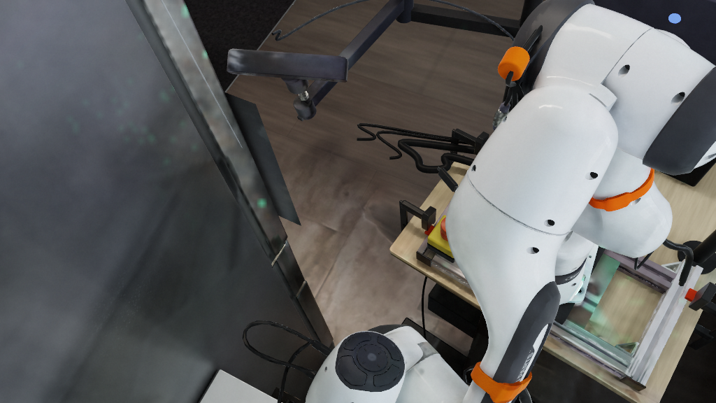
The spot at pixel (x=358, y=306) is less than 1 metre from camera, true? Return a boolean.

false

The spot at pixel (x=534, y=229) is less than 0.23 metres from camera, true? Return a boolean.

false

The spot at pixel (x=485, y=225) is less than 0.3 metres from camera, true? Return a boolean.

false

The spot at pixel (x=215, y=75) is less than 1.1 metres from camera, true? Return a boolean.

true

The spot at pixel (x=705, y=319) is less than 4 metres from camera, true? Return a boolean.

true

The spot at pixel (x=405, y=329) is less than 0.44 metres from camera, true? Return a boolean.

false

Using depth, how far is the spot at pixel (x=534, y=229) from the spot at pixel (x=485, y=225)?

They're about 0.042 metres apart.

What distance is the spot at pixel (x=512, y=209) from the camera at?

Somewhere near 0.468 metres.

